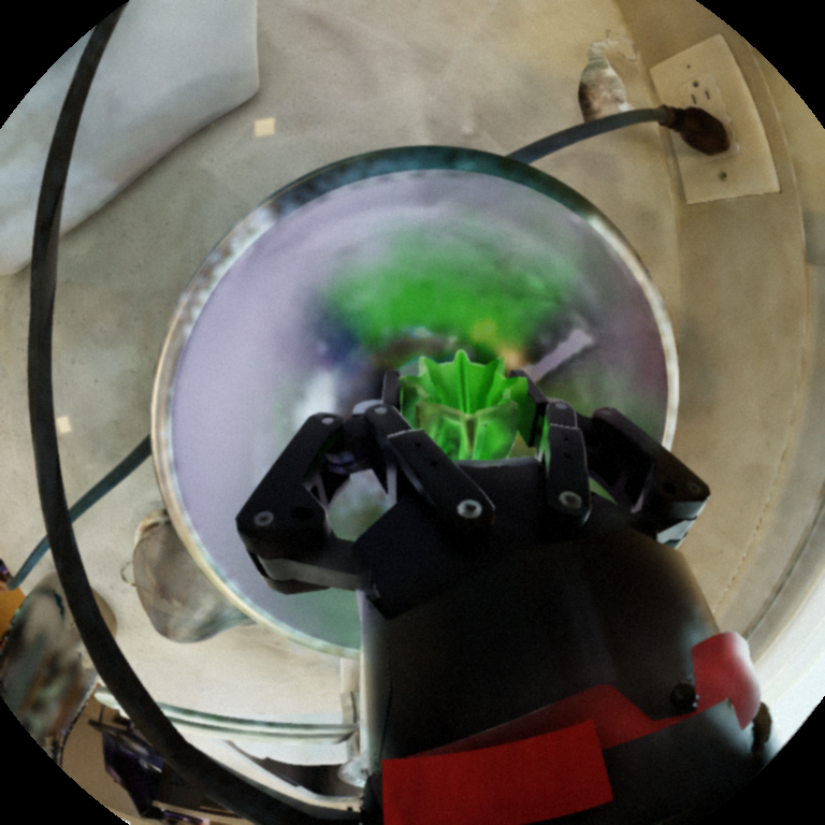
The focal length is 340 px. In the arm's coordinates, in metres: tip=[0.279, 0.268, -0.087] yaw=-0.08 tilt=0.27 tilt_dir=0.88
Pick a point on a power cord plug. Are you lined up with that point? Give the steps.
Power cord plug: at (676, 125)
Going straight down, the gripper lands at: (451, 381)
Offset right in the picture ≈ 0.123 m
Offset up in the picture ≈ 0.160 m
Picture right, in the arm's axes = (cos(yaw), sin(yaw)) = (cos(-0.08), sin(-0.08)) = (0.997, -0.080)
Picture up, in the arm's axes = (-sin(yaw), cos(yaw)) = (0.080, 0.997)
Move = offset right × picture right + offset up × picture up = 0.123 × (0.997, -0.080) + 0.160 × (0.080, 0.997) = (0.135, 0.150) m
New position = tip + move = (0.279, 0.268) + (0.135, 0.150) = (0.414, 0.418) m
Length of the move = √(0.135² + 0.150²) = 0.202 m
Lined up (within 0.02 m)? 0.202 ≥ 0.02, so no
